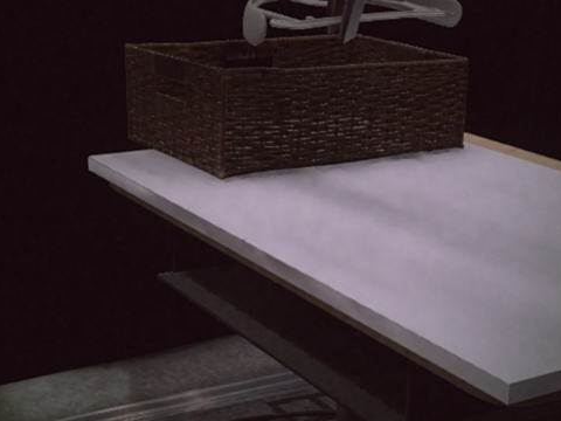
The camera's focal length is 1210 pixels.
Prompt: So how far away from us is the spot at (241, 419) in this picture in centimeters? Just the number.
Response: 226

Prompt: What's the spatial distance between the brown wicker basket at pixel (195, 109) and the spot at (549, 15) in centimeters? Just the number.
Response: 124

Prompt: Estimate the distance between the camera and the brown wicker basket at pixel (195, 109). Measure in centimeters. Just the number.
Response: 146

